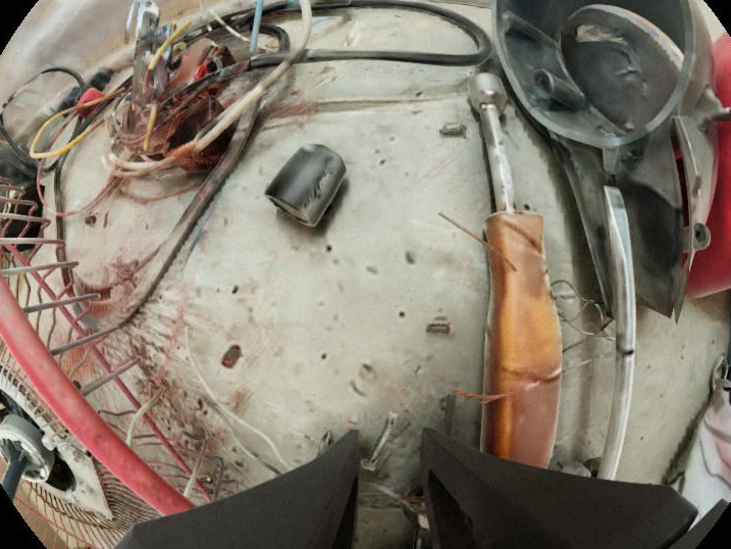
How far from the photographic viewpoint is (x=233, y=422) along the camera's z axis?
4.00 inches

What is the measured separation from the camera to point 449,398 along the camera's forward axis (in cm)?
9.0

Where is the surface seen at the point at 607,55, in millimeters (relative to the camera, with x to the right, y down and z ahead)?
(122, -110, 82)

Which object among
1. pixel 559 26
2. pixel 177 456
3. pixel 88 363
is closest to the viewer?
pixel 177 456

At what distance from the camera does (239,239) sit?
113mm

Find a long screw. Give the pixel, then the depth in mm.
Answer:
[388, 422], 91 mm

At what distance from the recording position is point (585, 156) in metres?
0.089

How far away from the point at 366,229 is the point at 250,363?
0.068 metres

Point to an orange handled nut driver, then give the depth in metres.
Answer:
(533, 336), 0.076 metres

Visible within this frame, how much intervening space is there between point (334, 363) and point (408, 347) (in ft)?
0.086

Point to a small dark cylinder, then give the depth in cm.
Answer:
(308, 201), 9.2 cm

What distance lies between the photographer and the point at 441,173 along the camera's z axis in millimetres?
106

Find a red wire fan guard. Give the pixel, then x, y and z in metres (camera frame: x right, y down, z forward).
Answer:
(109, 445), at (-0.040, 0.027, 0.028)

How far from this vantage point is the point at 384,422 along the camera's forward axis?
0.305 feet

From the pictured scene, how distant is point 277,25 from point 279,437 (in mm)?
227

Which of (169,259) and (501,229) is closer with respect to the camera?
(501,229)

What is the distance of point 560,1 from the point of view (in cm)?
8.1

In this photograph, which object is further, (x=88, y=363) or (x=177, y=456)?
(x=88, y=363)

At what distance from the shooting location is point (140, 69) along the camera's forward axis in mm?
101

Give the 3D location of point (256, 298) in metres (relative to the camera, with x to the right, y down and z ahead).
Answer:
(-0.042, 0.009, 0.108)

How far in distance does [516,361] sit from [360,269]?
6.0 cm
